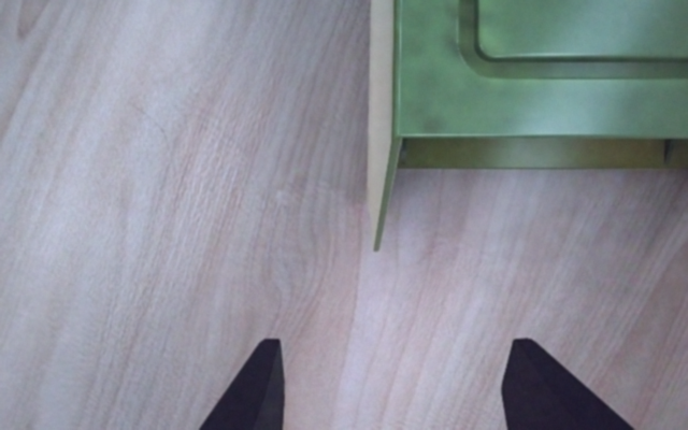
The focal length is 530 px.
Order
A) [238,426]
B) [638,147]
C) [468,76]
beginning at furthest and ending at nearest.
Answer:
[638,147] → [468,76] → [238,426]

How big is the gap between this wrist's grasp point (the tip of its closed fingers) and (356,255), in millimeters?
133

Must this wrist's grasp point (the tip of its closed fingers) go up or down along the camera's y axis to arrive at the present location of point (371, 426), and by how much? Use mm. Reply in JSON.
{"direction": "down", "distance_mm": 66}

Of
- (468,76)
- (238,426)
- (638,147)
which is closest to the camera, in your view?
(238,426)

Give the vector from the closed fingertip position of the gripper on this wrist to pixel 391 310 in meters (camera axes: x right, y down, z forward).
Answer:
(0.012, 0.015, 0.134)

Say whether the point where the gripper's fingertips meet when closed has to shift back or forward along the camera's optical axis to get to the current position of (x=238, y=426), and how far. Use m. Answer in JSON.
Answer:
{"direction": "back", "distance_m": 0.028}

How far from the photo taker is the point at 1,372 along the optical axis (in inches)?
8.99

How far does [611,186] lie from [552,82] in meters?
0.149

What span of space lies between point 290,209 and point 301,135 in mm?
31

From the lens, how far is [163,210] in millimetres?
224

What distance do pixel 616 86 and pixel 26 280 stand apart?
233 millimetres

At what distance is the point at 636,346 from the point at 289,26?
201 millimetres

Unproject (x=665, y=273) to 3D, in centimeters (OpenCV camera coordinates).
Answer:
(13.8, 2.5, 22.5)

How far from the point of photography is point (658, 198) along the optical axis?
0.732 feet

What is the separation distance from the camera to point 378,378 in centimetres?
22.8

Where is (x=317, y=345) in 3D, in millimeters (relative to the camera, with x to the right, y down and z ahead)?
(-11, 56, 227)

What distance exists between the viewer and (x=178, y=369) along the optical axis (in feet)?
0.748

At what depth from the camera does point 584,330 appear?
0.743 ft

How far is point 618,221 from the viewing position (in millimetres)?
224

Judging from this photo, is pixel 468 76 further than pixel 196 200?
No

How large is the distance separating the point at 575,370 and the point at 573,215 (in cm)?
6.7

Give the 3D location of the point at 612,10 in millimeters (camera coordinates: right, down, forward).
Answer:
(48, -37, 95)

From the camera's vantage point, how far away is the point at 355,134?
222mm

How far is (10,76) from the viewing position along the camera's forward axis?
0.221 m

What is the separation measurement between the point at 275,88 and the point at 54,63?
0.306 feet

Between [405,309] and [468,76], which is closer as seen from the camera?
[468,76]
